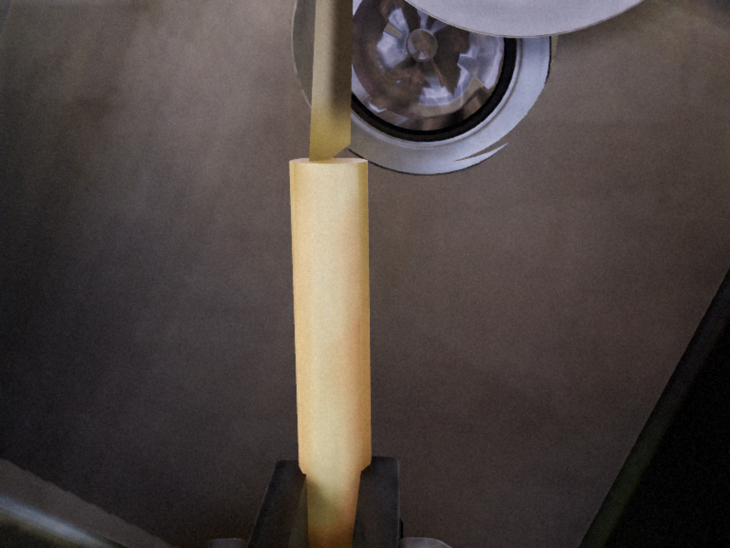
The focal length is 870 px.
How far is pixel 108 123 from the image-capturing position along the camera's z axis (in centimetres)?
37.8

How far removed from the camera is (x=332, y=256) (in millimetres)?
144

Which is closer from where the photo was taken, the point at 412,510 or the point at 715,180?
the point at 715,180

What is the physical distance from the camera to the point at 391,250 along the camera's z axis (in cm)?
38.5

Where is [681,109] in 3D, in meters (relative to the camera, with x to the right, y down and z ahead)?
(0.133, -0.069, 0.368)

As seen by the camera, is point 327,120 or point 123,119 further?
point 123,119

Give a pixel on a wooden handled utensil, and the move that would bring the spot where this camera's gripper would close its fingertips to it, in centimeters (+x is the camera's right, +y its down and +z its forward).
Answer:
[320, 334], offset (-0.2, -3.4, -1.7)

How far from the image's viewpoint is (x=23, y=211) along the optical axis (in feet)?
1.270

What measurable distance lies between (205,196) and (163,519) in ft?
0.514

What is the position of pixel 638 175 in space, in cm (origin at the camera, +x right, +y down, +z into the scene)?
(11.7, -4.2, 37.4)

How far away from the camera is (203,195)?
0.383 m

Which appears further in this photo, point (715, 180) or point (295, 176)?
point (715, 180)

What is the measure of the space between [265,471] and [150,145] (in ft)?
0.519

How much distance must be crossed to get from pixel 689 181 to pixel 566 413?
0.380 feet

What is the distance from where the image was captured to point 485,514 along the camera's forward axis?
40.9 cm

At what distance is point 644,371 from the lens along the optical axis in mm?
392

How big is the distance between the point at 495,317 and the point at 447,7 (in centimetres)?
13.6

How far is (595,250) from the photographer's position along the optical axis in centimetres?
38.2
